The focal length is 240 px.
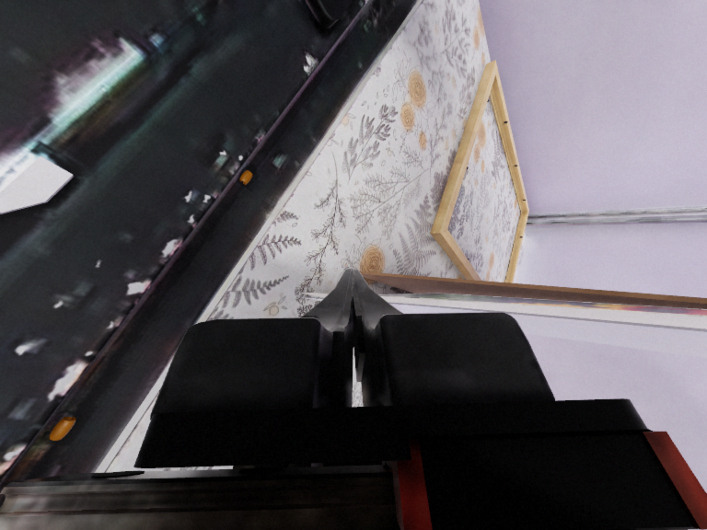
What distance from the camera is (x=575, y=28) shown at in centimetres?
39.8

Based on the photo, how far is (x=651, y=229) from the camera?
0.598 metres

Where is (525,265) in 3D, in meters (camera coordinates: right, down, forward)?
(0.526, 0.001, 0.729)

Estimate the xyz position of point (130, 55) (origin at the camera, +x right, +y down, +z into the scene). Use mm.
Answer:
(-106, -99, 113)

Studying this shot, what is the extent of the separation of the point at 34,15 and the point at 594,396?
85.7cm

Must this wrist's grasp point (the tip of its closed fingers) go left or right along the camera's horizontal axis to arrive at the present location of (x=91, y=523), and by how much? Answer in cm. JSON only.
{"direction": "left", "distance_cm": 2.9}

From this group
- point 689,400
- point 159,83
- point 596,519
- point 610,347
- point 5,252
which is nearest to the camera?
point 596,519

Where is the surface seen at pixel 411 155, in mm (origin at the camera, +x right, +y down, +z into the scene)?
(71, -133, 288)

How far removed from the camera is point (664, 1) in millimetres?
342

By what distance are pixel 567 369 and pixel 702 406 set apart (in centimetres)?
18.2

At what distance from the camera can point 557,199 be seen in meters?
0.684

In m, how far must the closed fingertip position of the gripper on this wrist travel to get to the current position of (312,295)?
0.075

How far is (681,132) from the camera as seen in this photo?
0.454m

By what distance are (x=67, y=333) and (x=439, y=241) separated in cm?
35.2

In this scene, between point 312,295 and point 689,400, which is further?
point 689,400

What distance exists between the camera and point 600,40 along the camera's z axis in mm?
398

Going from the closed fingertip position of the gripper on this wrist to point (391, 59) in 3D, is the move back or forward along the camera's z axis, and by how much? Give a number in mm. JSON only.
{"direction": "forward", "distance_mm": 104}

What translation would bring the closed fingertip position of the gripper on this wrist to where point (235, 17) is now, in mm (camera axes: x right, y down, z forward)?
(-71, -152, 1)

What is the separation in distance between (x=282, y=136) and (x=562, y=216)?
866 millimetres

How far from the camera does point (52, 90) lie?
3.88 inches

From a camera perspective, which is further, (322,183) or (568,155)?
(568,155)

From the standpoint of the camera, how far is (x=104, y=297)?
117 millimetres

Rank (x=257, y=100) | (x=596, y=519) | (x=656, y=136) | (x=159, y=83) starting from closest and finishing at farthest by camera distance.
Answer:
(x=596, y=519) < (x=159, y=83) < (x=257, y=100) < (x=656, y=136)

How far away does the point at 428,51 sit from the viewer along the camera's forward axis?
293 mm

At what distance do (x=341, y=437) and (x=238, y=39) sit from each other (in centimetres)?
21.1

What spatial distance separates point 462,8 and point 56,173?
0.498m

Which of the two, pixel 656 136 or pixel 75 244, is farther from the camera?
pixel 656 136
